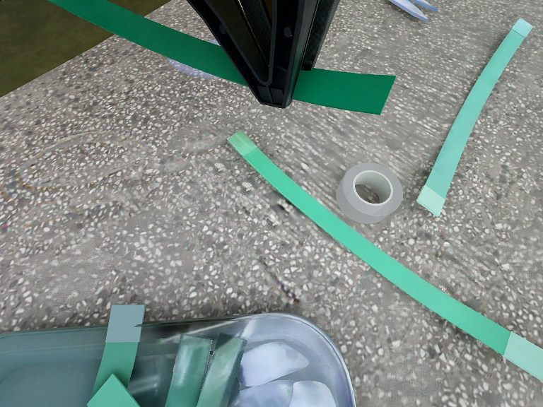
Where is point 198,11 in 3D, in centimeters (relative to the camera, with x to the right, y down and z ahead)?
(-2.4, -6.3, 7.7)

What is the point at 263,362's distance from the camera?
0.124 m

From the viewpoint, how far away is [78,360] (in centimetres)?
13.4

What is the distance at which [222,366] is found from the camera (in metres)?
0.122

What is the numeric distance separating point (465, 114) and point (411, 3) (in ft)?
0.517

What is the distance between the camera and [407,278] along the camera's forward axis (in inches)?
6.05

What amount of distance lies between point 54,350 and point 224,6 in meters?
0.179

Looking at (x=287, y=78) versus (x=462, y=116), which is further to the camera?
(x=462, y=116)

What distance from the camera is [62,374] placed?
13.3cm

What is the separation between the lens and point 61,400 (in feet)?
0.419

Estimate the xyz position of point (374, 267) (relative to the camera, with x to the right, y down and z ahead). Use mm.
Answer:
(68, 42, 156)

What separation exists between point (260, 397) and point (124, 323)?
0.265 feet

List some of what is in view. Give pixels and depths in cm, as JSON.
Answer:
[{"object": "tape roll", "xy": [386, 190], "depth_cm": 16.7}, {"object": "light green strip", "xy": [521, 357], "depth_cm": 12.3}, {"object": "strip offcut", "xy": [182, 377], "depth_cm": 12.2}]

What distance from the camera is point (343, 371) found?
120 millimetres

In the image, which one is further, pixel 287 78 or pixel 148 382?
pixel 148 382

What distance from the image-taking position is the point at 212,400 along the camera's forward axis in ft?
0.388

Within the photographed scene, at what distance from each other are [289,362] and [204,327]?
0.159ft
